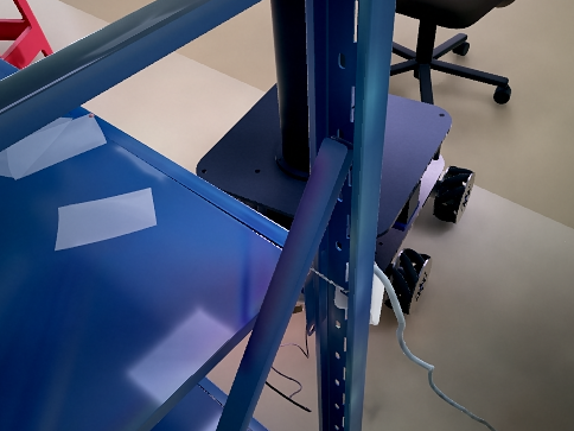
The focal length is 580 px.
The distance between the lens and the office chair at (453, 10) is 1.47 metres.
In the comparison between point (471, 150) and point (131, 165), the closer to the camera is point (131, 165).
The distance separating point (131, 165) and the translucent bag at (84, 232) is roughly 0.11 metres.
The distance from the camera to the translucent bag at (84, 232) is 0.57 metres.
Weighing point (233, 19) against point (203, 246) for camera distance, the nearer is point (203, 246).
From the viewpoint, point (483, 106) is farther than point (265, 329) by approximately 1.45 metres.
